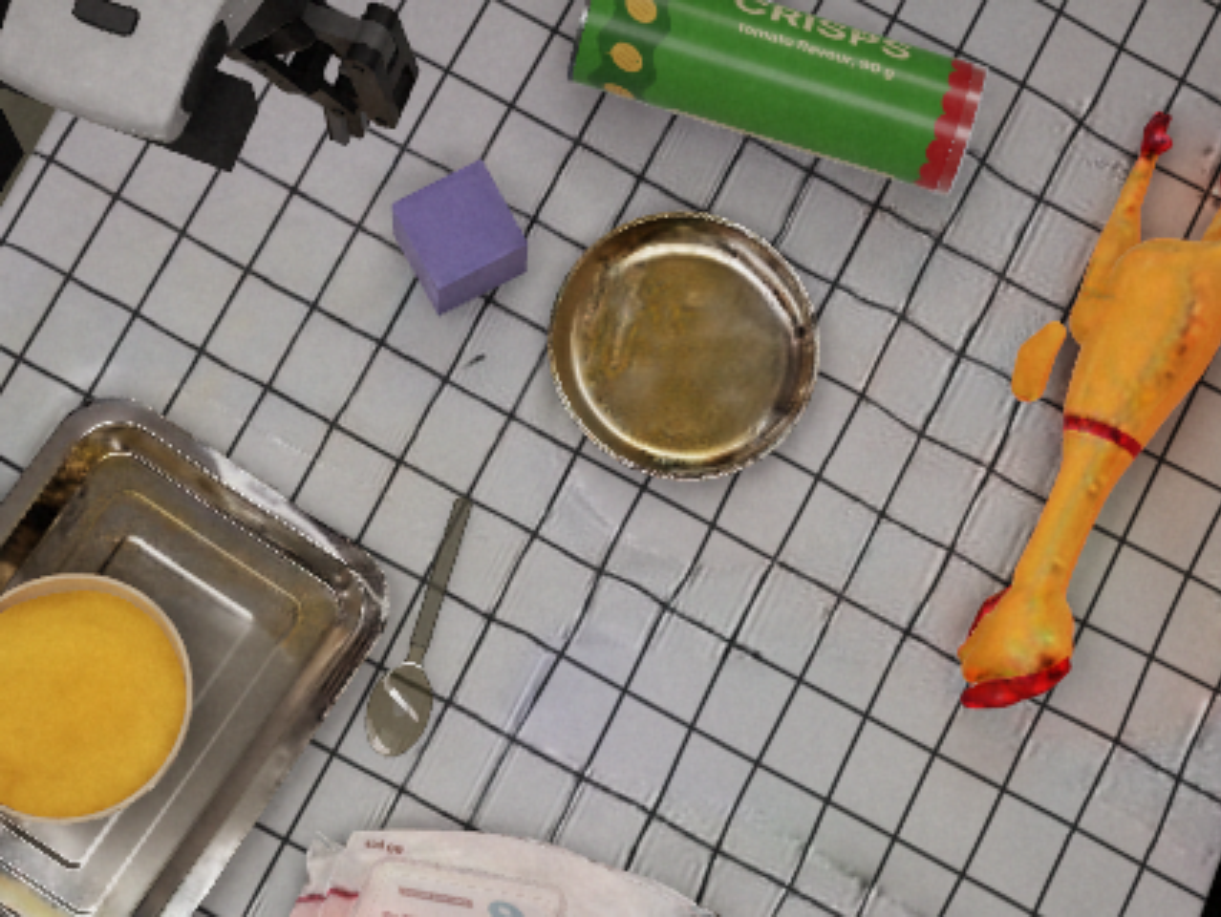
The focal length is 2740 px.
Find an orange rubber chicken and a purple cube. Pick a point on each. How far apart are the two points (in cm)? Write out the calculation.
Orange rubber chicken: at (1007, 657), depth ≈ 135.8 cm
Purple cube: at (437, 236), depth ≈ 136.2 cm
Offset across the image ≈ 35.2 cm
Depth offset = 136.2 - 135.8 = 0.4 cm
Total distance = √(offset across the image² + depth offset²) = √(35.2² + 0.4²) = 35.2 cm
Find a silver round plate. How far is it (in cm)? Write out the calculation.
Location: (715, 330)
Edges: (548, 346), (819, 346)
Size in the image = 819 - 548 = 271 px
True size ≈ 13.9 cm
Depth = focal length × true size / size in the image = 2740 × 13.9 / 271 = 140.5 cm
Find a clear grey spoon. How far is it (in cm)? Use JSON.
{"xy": [411, 709], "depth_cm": 136.1}
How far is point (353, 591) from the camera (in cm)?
136.0
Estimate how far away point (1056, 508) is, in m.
1.378
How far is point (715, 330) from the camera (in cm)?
141.7
